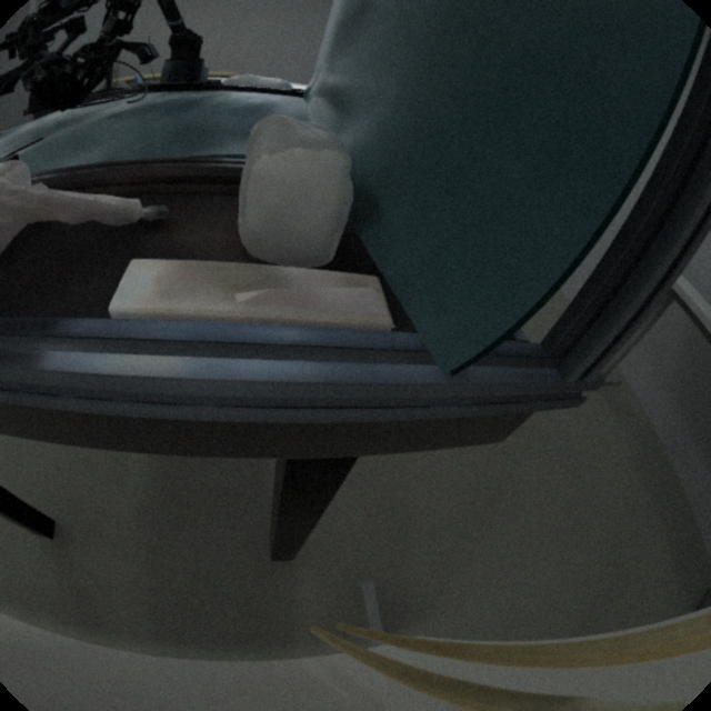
Input: I'm trying to figure out if pixel (324, 313) or pixel (534, 257) is closer to the camera. Which?
1) pixel (324, 313)
2) pixel (534, 257)
Output: 2) pixel (534, 257)
Input: How far does the camera sit from pixel (209, 252)?
1) 25.7 centimetres
2) 13.7 centimetres
Output: 2) 13.7 centimetres
Input: How far does the camera sit from the cream rectangular block at (279, 294)?
1) 49.9 centimetres
2) 27.9 centimetres
3) 8.7 centimetres
4) 15.6 centimetres
Output: 3) 8.7 centimetres
Input: What depth would a depth sensor at the camera report for pixel (53, 296)?
1) 2.0 centimetres
2) 4.4 centimetres
3) 21.1 centimetres
4) 9.6 centimetres
Output: 4) 9.6 centimetres
Input: the depth at pixel (363, 278)?
1) 2.7 centimetres
2) 10.9 centimetres
3) 5.4 centimetres
Output: 2) 10.9 centimetres
Input: Find the distance between pixel (254, 323) and the camera.
1) 23.4 centimetres
2) 38.4 centimetres
3) 8.6 centimetres
4) 14.2 centimetres
Output: 3) 8.6 centimetres
Input: distance camera pixel (380, 450)
1) 17.1 centimetres
2) 11.8 centimetres
Output: 2) 11.8 centimetres
Input: how far between pixel (53, 296) and the cream rectangular block at (279, 294)
1) 10.6 centimetres
2) 6.8 centimetres
3) 16.5 centimetres
4) 25.7 centimetres
Output: 1) 10.6 centimetres
